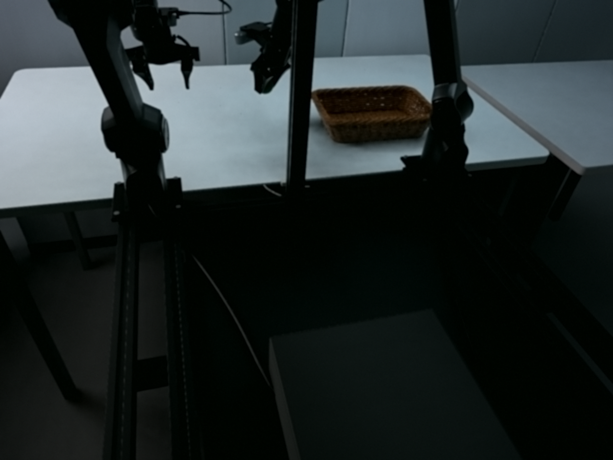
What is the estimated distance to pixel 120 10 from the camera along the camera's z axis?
1.762 ft

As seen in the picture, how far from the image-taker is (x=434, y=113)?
0.880m

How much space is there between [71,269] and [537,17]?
2.012m

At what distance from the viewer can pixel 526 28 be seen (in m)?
1.732

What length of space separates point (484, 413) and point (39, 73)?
1447mm

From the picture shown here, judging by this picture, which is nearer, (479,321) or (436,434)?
(436,434)

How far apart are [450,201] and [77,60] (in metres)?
1.199

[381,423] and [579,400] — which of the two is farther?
[579,400]

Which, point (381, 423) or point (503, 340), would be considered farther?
point (503, 340)

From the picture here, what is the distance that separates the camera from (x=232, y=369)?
0.615 meters

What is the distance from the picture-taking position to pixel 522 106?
137.2 cm

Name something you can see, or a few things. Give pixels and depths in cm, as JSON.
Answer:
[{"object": "brown wicker basket", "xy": [345, 123], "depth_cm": 106.9}]

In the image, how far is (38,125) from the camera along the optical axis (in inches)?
43.64

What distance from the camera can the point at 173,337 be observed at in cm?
62.1

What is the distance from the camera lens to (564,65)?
167.6 centimetres

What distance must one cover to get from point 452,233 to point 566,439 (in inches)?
15.39

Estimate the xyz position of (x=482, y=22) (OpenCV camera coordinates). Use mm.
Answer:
(641, -756, 1669)

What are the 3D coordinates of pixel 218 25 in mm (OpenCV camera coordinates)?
(-277, -646, 1442)
